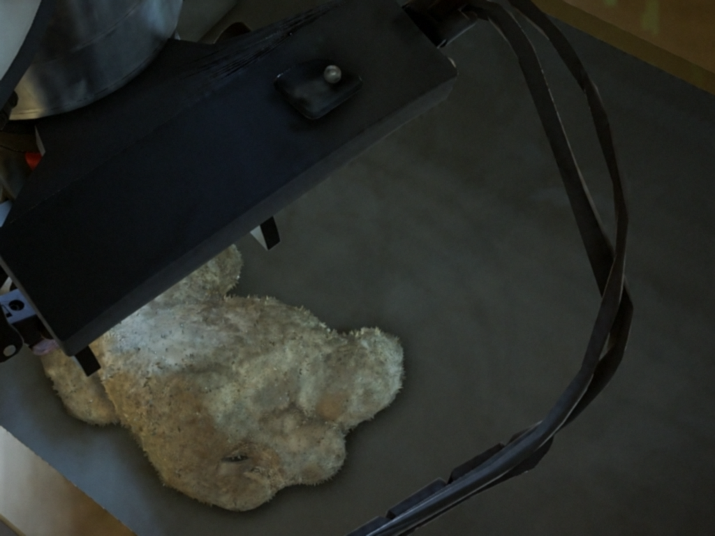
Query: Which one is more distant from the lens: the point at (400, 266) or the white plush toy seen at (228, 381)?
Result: the point at (400, 266)
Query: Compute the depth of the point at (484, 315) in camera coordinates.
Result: around 64.5 cm
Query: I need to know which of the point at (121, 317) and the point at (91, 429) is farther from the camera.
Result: the point at (91, 429)
